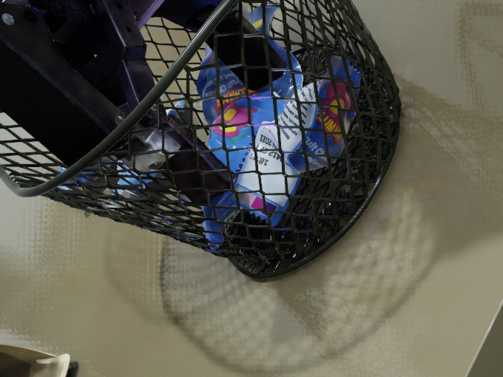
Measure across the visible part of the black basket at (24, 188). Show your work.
Physical size: about 12.7 cm
Edges: (103, 217), (370, 33)
Apparent size = sqrt((370 - 103)^2 + (217 - 33)^2) = 324 px
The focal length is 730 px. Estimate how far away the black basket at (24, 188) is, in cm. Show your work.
Distance from the camera = focal length * physical size / apparent size = 730 * 12.7 / 324 = 28.6 cm
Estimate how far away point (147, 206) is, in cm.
44.3
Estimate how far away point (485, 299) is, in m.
0.241
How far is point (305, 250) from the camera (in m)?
0.318
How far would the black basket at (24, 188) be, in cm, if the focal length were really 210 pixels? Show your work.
Distance from the camera = focal length * physical size / apparent size = 210 * 12.7 / 324 = 8.2 cm
